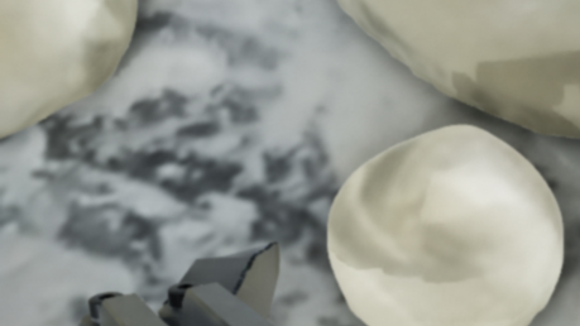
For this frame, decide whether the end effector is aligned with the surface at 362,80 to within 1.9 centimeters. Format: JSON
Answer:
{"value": false}
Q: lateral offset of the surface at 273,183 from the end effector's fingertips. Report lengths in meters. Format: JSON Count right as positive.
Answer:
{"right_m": -0.049}
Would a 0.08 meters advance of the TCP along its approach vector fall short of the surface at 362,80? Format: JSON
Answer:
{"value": false}
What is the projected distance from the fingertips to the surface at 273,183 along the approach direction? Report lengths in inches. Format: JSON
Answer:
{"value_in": 1.3}
